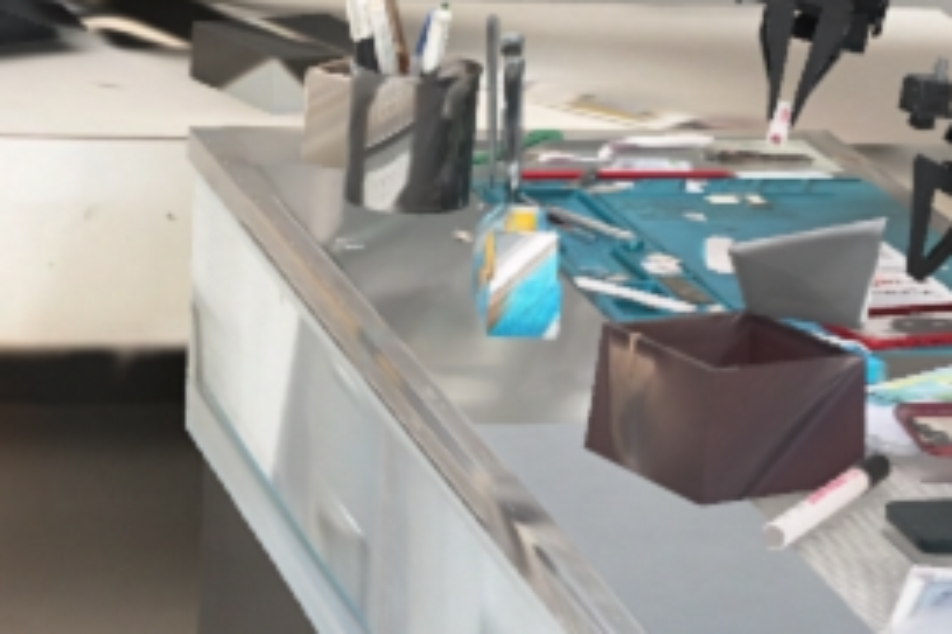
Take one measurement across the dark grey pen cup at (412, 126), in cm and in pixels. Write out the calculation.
Real span ≈ 9.5 cm
Endpoints: (407, 213), (415, 77)
Span in the image = √((415 - 407)² + (213 - 77)²) = 136 px
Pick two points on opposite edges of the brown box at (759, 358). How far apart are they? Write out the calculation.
Real span ≈ 15.7 cm
Endpoints: (598, 345), (867, 368)
Span in the image = √((867 - 598)² + (368 - 345)²) = 270 px
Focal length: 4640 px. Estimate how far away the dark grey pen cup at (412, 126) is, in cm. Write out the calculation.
Distance = focal length × real span / span in the image = 4640 × 9.5 / 136 = 324.1 cm
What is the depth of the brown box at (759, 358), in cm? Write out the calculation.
Distance = focal length × real span / span in the image = 4640 × 15.7 / 270 = 269.8 cm
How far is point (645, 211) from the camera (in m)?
3.258
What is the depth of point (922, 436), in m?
2.718
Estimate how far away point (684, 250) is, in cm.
315.9
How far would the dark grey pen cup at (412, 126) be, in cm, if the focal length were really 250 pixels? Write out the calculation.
Distance = focal length × real span / span in the image = 250 × 9.5 / 136 = 17.5 cm
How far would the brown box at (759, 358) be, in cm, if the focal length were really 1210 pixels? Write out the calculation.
Distance = focal length × real span / span in the image = 1210 × 15.7 / 270 = 70.4 cm
